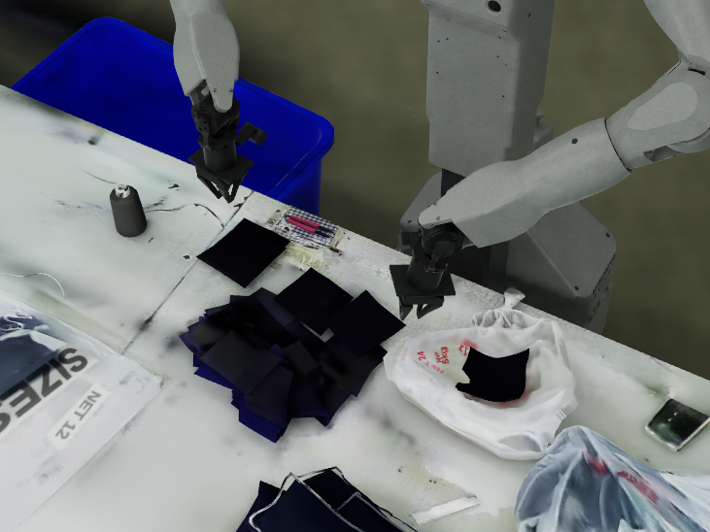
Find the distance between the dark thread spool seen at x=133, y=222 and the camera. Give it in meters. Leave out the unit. 2.77
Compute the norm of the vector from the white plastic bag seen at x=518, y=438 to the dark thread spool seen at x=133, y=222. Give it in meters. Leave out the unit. 0.88
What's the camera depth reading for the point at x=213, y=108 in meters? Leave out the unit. 2.44
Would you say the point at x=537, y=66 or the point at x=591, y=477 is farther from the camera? point at x=537, y=66
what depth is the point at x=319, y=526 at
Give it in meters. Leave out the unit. 2.29
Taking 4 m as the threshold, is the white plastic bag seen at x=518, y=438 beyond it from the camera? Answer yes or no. no
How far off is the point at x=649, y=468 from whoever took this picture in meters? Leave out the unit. 2.32
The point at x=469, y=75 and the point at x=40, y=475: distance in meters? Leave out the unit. 1.05
